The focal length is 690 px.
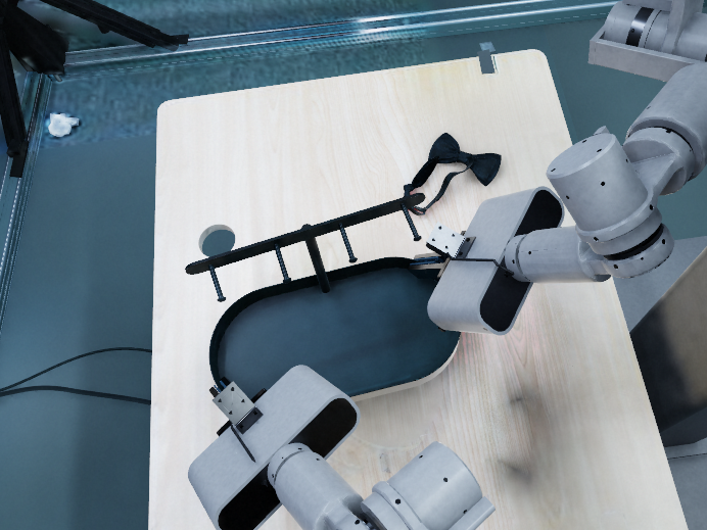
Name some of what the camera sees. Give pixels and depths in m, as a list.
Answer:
- black stand (384, 314): 0.838 m
- black bow tie (482, 164): 0.939 m

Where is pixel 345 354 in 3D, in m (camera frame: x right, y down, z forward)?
(-0.008, 0.106, 0.823)

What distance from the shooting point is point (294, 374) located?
2.338ft

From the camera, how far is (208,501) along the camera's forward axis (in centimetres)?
63.7

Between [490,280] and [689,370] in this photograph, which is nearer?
[490,280]

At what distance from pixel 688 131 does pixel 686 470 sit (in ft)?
2.430

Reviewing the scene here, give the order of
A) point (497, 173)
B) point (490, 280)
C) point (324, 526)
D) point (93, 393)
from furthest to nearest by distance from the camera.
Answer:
point (93, 393), point (497, 173), point (490, 280), point (324, 526)

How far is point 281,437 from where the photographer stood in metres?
0.646

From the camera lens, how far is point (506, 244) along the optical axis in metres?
0.664

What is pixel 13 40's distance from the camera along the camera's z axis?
5.640ft

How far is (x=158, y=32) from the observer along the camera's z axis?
179.6 centimetres

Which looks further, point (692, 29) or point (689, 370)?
point (689, 370)

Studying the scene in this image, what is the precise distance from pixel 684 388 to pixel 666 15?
1.378 feet

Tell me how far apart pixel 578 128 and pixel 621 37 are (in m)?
1.044

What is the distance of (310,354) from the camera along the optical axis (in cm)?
82.7

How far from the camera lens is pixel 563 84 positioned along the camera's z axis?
175.1cm

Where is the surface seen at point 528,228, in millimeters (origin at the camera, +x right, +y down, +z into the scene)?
(175, -37, 678)

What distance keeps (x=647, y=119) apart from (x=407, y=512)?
14.79 inches
